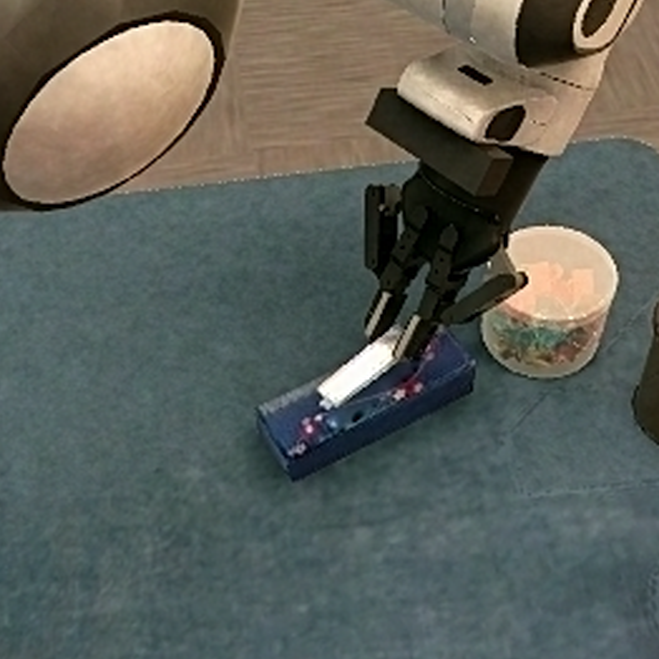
(1) I want the one farther from the camera, the spot at x=51, y=1 or the spot at x=335, y=16.
Solution: The spot at x=335, y=16
(2) I want the one farther from the camera, the spot at x=13, y=174 or the spot at x=494, y=111.
Solution: The spot at x=494, y=111
(3) I want the one farther from the camera, the spot at x=474, y=74 or the spot at x=378, y=330.
Solution: The spot at x=378, y=330
(4) what is distance between the spot at x=494, y=111 and the spot at x=474, y=74
Give it in inches.
Solution: 1.4 inches
(5) Between the spot at x=378, y=330 and the spot at x=531, y=116, what's the distance? Give it in inches.
Solution: 7.7 inches
(6) So how far is the spot at x=335, y=16 from the spot at x=51, y=1? Give it in inches.
Solution: 87.8 inches
(7) How much distance separates the camera from the spot at x=531, y=116? Give it in inches.
Solution: 28.7 inches
